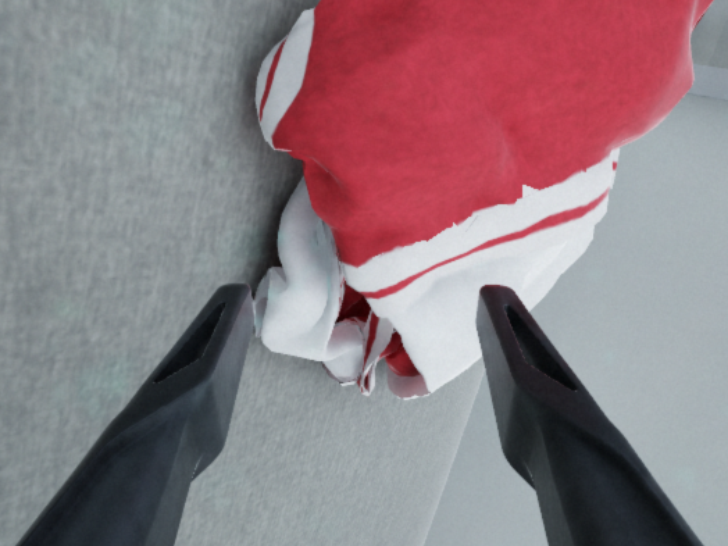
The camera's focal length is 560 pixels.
- The spot at pixel column 116, row 156 closer than 3.2 inches to the lens?
- Nope.
- Find the distance between the spot at pixel column 228, row 15 and the spot at pixel column 716, row 448.
- 23 inches.
- how far apart the spot at pixel column 116, row 156 and the spot at pixel column 338, row 432
- 6 inches.
- how far the spot at pixel column 238, row 171 from the spot at pixel column 584, row 271
- 21 inches.
- In terms of distance from the camera, by what margin does the spot at pixel column 716, row 448 exceed the spot at pixel column 338, row 432?
- 12 inches.
- How much distance separates the camera from the spot at pixel column 593, row 25?
- 6 inches.
- How far away does the spot at pixel column 584, row 271 sit from the point where this was shot?
- 24 inches.
